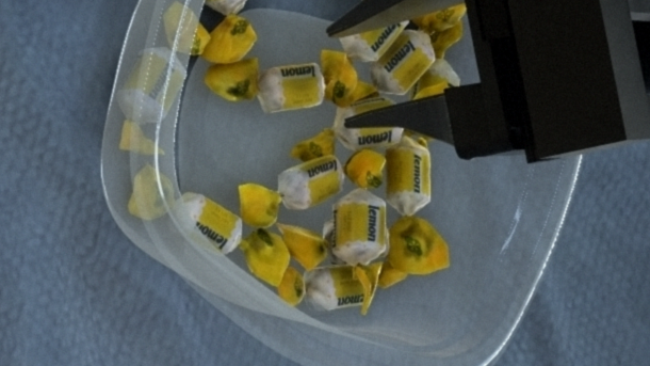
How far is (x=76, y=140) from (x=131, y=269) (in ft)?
0.15

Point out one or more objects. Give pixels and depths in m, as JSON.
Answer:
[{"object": "sweet", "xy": [281, 81], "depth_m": 1.077}]

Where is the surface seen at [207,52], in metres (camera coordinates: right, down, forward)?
(-0.038, -0.042, 1.071)

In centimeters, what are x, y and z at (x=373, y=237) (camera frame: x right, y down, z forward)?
(1.6, 1.8, 108.3)

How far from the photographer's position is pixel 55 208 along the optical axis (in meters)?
1.04

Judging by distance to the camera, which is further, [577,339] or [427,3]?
[577,339]

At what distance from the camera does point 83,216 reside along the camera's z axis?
104.3 centimetres

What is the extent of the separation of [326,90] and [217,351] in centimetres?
9.5

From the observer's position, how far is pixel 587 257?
3.860ft

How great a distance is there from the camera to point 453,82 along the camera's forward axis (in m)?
1.12

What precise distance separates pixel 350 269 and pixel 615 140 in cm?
23.3

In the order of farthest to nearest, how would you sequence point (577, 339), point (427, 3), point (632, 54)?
1. point (577, 339)
2. point (427, 3)
3. point (632, 54)

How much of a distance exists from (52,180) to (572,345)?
22.4 cm

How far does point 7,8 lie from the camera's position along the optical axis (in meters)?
1.02

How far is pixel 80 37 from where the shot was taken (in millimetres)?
1044

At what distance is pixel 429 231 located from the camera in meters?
1.11

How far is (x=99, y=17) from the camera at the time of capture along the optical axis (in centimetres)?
104.9

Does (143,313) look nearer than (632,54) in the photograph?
No
